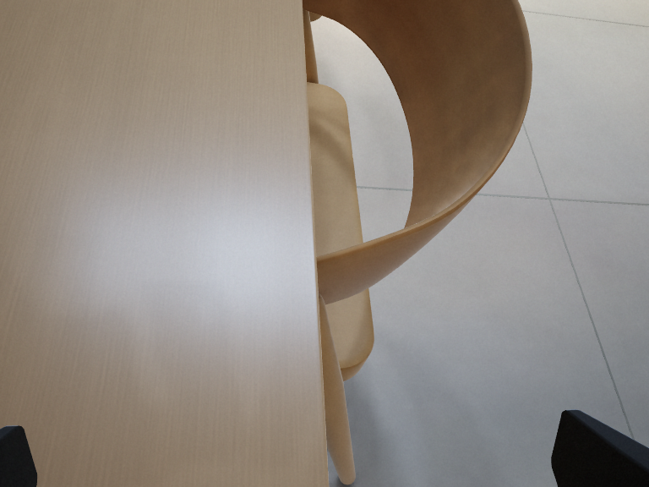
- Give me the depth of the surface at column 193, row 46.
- Depth: 38.0 cm.
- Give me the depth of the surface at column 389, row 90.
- Depth: 153.7 cm.
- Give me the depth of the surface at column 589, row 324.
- Depth: 123.2 cm.
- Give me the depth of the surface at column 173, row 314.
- Depth: 27.4 cm.
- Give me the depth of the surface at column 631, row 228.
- Depth: 141.4 cm.
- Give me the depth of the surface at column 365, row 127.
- Depth: 144.3 cm.
